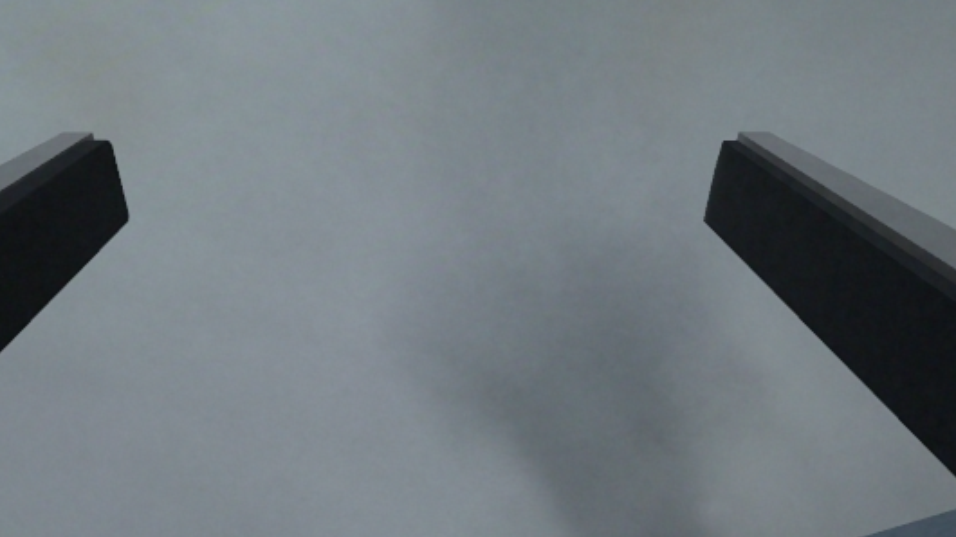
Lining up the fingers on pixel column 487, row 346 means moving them 37 mm to the right and 158 mm down.
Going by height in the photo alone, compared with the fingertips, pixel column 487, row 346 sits lower.
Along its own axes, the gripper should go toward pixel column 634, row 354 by 111 mm to the right and 162 mm down.
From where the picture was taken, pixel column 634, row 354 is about 297 mm away.
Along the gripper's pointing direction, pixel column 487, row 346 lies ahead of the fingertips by 160 mm.
